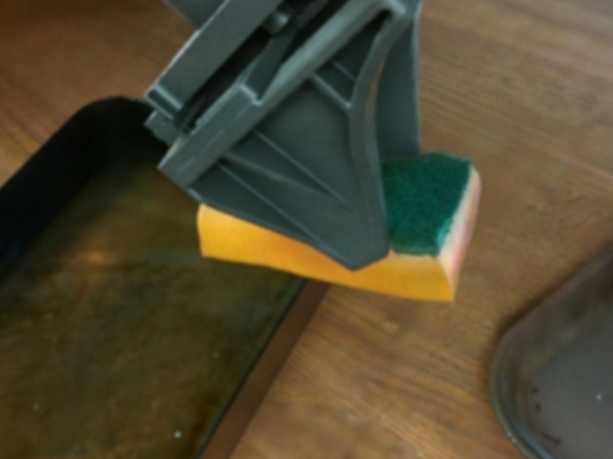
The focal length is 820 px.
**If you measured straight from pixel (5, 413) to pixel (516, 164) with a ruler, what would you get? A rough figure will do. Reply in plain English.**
Estimated: 31 cm.

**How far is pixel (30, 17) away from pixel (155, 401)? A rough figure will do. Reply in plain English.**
40 cm or so.

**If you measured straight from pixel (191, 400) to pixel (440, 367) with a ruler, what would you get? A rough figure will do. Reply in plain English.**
12 cm

